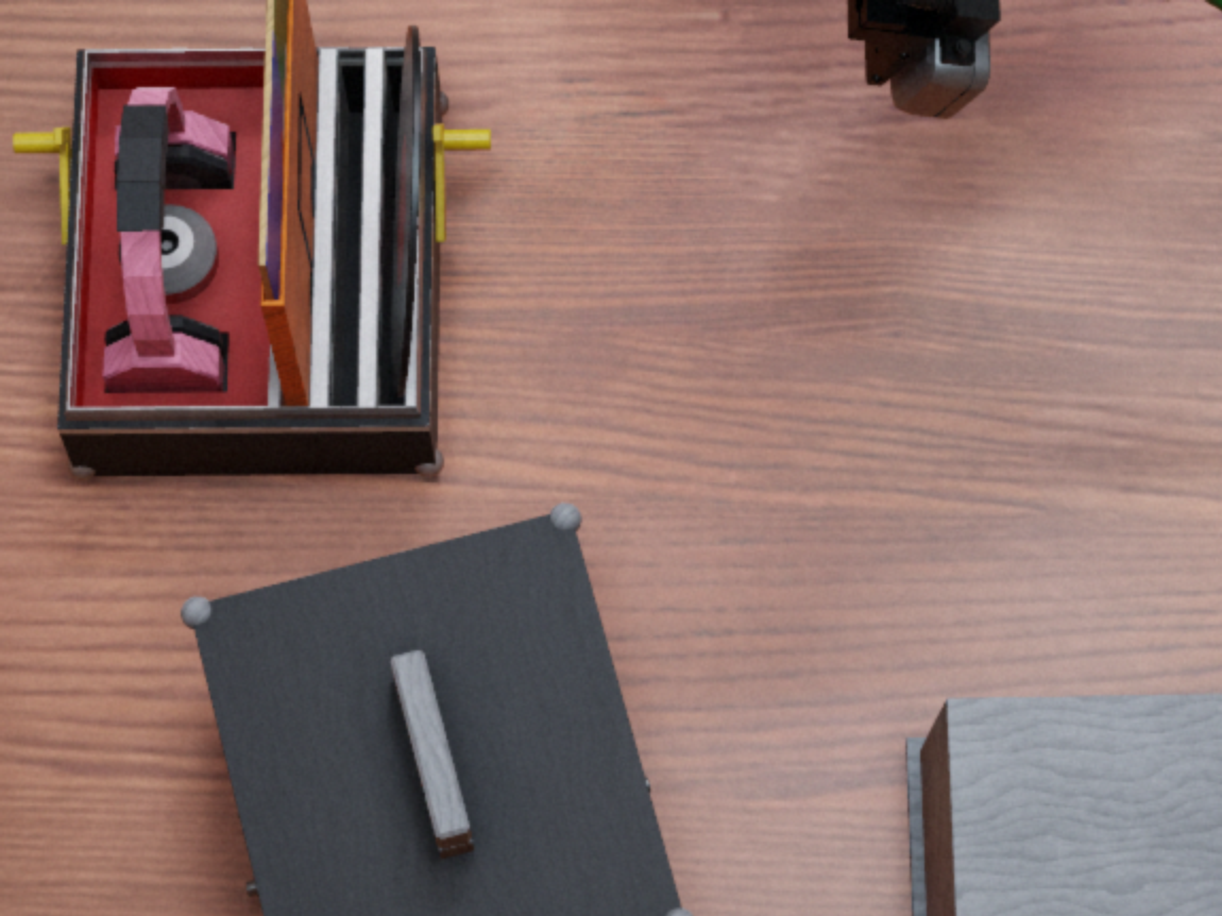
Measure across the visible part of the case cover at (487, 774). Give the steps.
Real size ≈ 14.0 cm
Endpoints: (244, 836), (634, 737)
Size in pixels = √((634 − 244)² + (836 − 737)²) = 402 px
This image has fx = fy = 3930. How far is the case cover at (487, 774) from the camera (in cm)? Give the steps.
Distance from the camera = focal length × real size / size in pixels = 3930 × 14.0 / 402 = 136.9 cm
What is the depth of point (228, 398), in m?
1.509
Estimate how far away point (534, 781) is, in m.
1.371
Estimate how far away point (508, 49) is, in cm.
159.1
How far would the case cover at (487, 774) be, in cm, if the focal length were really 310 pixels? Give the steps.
Distance from the camera = focal length × real size / size in pixels = 310 × 14.0 / 402 = 10.8 cm
